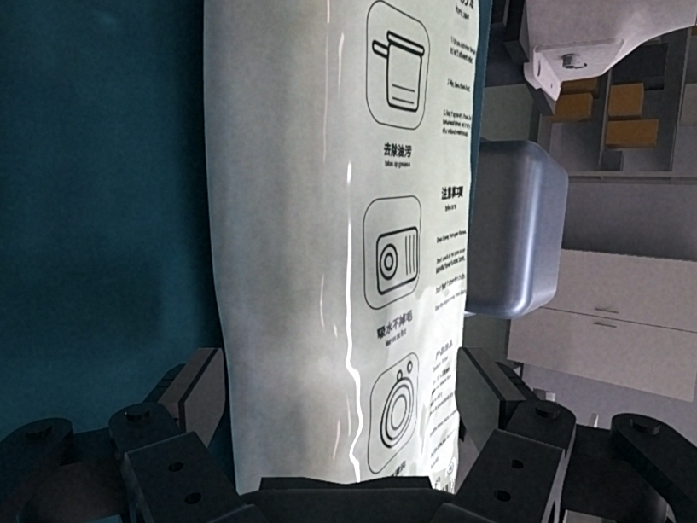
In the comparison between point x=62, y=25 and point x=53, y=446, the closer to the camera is point x=53, y=446.
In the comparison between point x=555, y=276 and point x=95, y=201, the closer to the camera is point x=95, y=201.
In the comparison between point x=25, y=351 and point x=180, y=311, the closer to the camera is point x=25, y=351.
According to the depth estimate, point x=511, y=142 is 522 mm from the camera.
